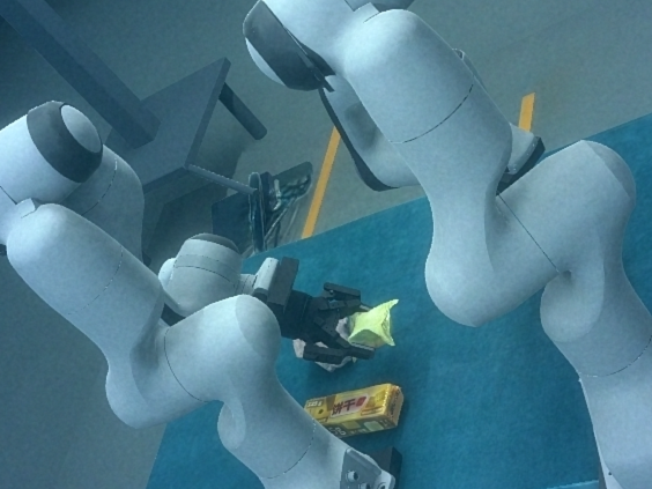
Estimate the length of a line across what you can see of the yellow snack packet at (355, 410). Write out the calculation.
Actual size: about 6.7 cm
Opposite edges: (351, 390), (360, 433)
Size in pixels = sqrt((360 - 351)^2 + (433 - 390)^2) = 44 px
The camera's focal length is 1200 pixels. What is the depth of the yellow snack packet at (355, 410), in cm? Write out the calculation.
Depth = focal length * actual size / size in pixels = 1200 * 6.7 / 44 = 182.7 cm
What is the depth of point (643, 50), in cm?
337.8
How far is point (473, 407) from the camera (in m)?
1.732
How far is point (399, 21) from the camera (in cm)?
116.8
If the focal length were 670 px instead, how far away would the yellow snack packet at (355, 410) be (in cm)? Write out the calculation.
Depth = focal length * actual size / size in pixels = 670 * 6.7 / 44 = 102.0 cm
